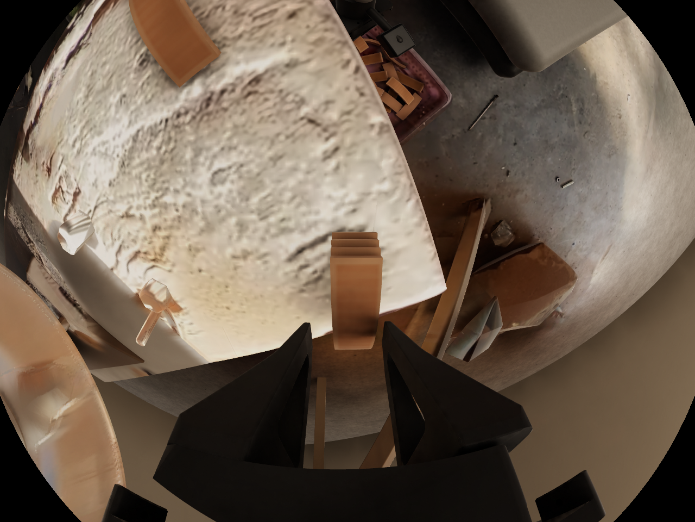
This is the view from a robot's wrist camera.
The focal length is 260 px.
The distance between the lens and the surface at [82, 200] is 9.9 centimetres.
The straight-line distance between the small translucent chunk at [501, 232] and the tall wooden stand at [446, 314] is 36.2 centimetres.
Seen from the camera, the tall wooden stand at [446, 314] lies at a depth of 47.4 centimetres.
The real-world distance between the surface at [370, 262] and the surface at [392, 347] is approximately 3.5 centimetres.
